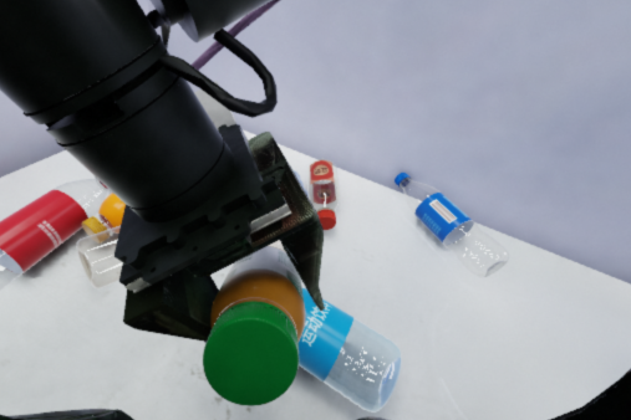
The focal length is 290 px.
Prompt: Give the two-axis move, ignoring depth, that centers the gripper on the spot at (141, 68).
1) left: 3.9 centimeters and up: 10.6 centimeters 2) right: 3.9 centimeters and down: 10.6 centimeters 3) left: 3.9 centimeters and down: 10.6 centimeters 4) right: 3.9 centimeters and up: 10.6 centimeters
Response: 1)

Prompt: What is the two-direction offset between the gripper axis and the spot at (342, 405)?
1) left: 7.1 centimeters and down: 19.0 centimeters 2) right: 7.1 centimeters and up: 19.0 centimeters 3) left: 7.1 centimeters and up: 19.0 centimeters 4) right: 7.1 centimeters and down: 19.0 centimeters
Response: 4)

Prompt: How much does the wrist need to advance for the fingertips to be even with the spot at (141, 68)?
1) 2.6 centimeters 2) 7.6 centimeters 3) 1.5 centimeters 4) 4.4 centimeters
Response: 1)

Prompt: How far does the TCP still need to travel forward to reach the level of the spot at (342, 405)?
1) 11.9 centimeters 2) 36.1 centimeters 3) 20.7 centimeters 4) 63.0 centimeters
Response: 3)

